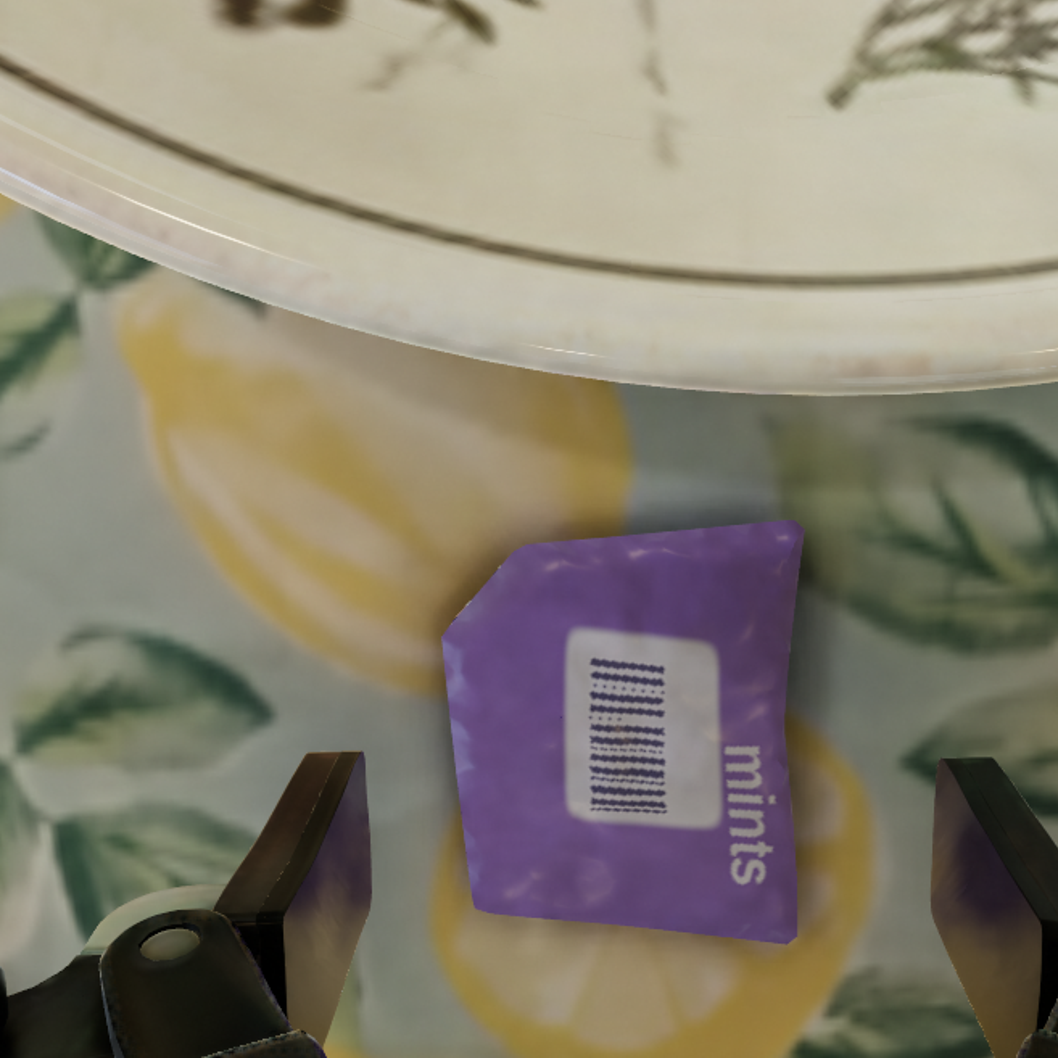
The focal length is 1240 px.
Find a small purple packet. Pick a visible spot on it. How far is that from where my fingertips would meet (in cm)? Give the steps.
Where the fingertips would meet: at (646, 801), depth ~ 15.9 cm
Small purple packet: at (683, 633), depth ~ 18.3 cm
Forward = object depth - fingertip depth = 18.3 - 15.9 = 2.4 cm
Right of the fingertips ~ 0.6 cm
Down from the fingertips ~ -1.8 cm
Straight-line distance = sqrt(forward**2 + right**2 + down**2) = sqrt(2.4**2 + 0.6**2 + (-1.8)**2) = 3.1 cm
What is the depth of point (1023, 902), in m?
0.12
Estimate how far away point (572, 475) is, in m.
0.19
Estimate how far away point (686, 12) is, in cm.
14.9
